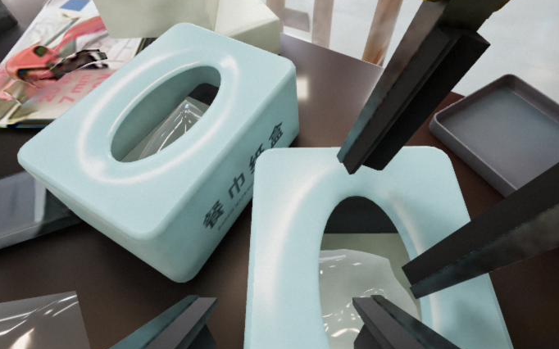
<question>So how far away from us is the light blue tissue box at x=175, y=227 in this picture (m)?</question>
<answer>approximately 0.166 m</answer>
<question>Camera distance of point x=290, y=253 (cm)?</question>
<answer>approximately 14.7 cm</answer>
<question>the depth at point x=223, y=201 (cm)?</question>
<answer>approximately 20.1 cm</answer>
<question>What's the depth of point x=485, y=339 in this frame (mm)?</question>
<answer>approximately 125 mm</answer>
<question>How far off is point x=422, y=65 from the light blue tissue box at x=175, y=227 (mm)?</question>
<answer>approximately 135 mm</answer>
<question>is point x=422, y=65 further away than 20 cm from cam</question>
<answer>no</answer>
